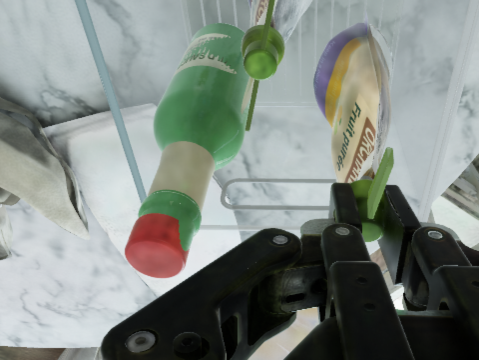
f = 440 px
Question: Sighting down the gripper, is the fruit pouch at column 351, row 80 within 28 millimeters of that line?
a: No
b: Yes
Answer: a

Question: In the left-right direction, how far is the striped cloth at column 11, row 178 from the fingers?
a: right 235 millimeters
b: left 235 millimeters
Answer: b

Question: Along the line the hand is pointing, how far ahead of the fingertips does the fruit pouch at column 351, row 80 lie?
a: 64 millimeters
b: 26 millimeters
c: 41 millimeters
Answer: c

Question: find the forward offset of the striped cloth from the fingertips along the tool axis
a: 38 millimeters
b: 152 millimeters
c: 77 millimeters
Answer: b

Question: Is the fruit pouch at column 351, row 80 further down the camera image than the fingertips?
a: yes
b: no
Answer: b

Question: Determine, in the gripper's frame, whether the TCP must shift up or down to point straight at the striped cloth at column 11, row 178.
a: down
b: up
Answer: a

